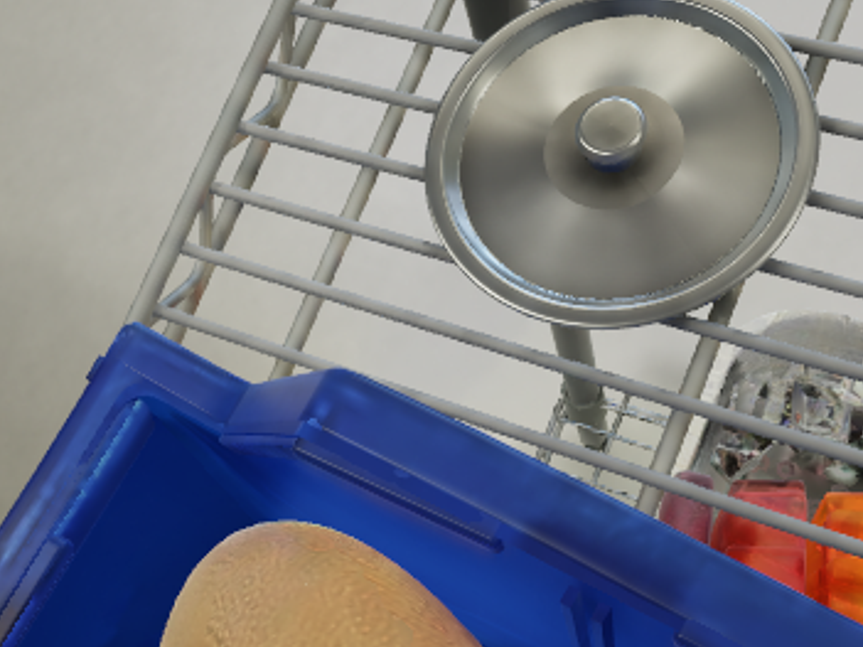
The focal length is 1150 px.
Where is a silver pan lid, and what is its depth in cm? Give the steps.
Pixel: (662, 143)
Edges: (425, 157), (818, 157)
Apparent size = 818 − 425 = 393 px
Actual size ≈ 9.8 cm
Depth = focal length × actual size / apparent size = 1150 × 9.8 / 393 = 28.7 cm
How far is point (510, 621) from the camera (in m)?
0.218
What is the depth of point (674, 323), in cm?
28.5
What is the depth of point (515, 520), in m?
0.147
